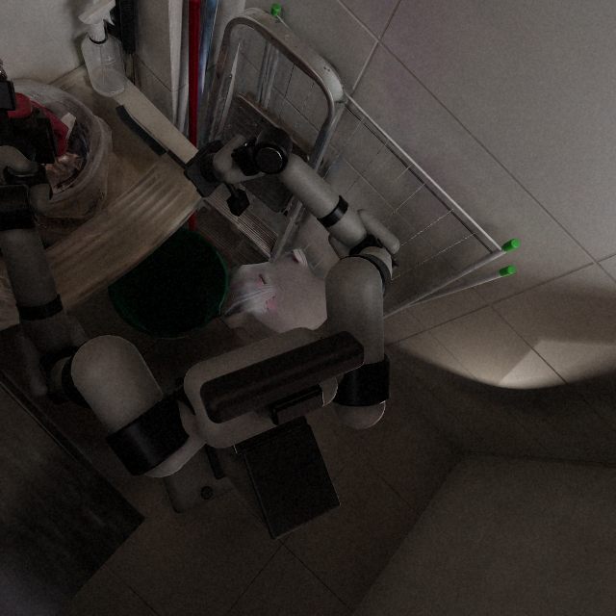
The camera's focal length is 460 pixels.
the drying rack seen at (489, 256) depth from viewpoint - 101.8 centimeters
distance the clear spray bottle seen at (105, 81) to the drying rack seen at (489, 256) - 93.4 centimeters
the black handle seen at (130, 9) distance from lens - 94.8 centimeters
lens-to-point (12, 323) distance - 84.8 centimeters
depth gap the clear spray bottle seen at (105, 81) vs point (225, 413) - 57.2 centimeters
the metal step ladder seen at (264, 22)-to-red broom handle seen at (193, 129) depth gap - 29.7 centimeters
